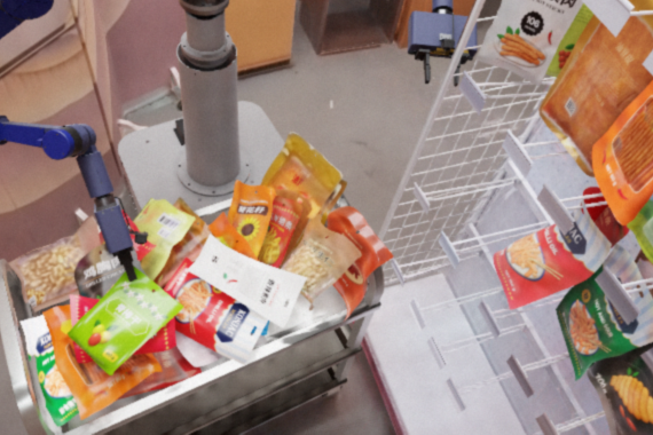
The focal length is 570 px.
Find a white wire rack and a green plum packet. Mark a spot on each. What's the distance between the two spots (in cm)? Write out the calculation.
White wire rack: pixel (464, 321), depth ≈ 186.1 cm
Green plum packet: pixel (128, 319), depth ≈ 111.0 cm
Offset across the image ≈ 88.4 cm
Depth offset = 186.1 - 111.0 = 75.1 cm
Distance = √(offset across the image² + depth offset²) = √(88.4² + 75.1²) = 116.0 cm
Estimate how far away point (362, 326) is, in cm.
139.8
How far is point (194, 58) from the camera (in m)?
1.473
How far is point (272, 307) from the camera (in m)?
1.248
